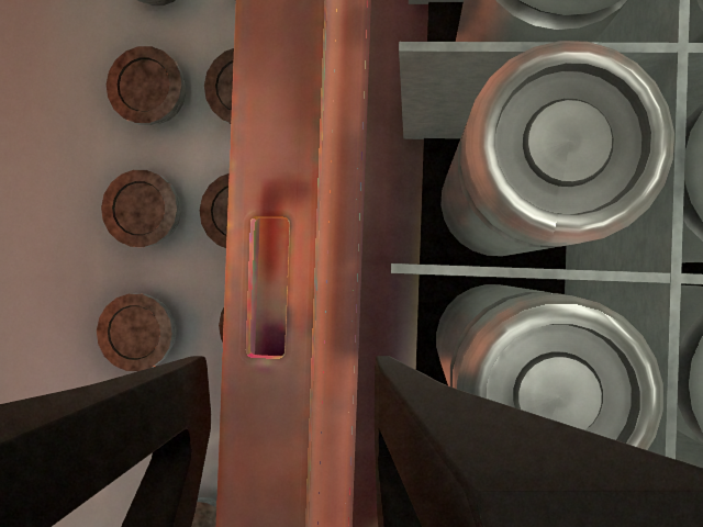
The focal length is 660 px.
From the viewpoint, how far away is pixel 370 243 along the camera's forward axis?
0.20m

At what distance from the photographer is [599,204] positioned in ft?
0.34

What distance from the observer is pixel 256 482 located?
0.10 meters

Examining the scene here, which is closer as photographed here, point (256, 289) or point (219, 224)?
point (256, 289)

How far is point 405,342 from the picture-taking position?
0.20 m

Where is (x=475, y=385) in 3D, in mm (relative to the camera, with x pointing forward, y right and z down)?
(105, 20, 20)

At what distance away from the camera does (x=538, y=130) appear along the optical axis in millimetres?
105

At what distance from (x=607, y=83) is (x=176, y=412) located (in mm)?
84

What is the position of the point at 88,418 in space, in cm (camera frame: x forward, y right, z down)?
(6.7, -2.7, 1.6)

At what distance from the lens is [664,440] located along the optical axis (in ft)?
0.37

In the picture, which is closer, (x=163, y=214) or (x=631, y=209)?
(x=631, y=209)

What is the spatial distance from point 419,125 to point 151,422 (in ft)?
0.39

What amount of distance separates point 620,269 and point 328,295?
0.214 feet

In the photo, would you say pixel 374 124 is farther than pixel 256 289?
Yes

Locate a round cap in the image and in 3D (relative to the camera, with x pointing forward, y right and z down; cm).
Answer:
(143, 82), at (20.2, -6.4, -5.6)

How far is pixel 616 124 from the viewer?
0.10m

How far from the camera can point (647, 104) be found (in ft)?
0.33

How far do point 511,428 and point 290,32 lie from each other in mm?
71
